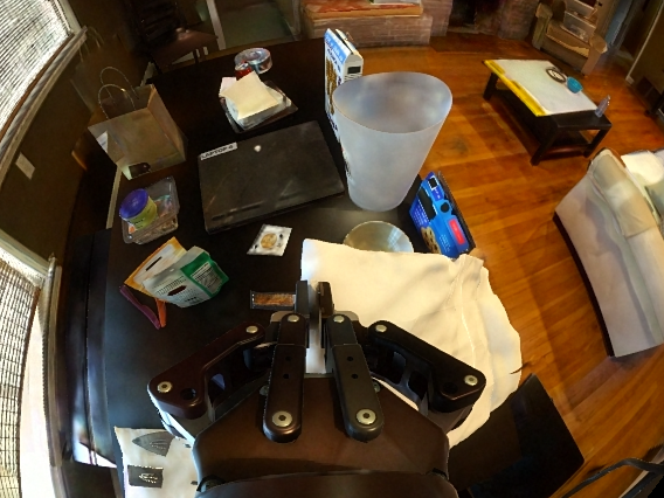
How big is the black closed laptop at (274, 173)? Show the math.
Real size ≈ 38.9 cm
Edge pixels: (201, 194), (331, 157)
Apparent size = sqrt((331 - 201)^2 + (194 - 157)^2) = 135 px
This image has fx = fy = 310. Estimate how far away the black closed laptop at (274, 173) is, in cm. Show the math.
Depth = focal length * real size / apparent size = 310 * 38.9 / 135 = 89.3 cm
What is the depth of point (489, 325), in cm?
36.6
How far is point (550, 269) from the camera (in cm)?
136.9
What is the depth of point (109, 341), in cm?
64.8
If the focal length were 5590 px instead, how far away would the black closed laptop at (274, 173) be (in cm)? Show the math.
Depth = focal length * real size / apparent size = 5590 * 38.9 / 135 = 1610.7 cm
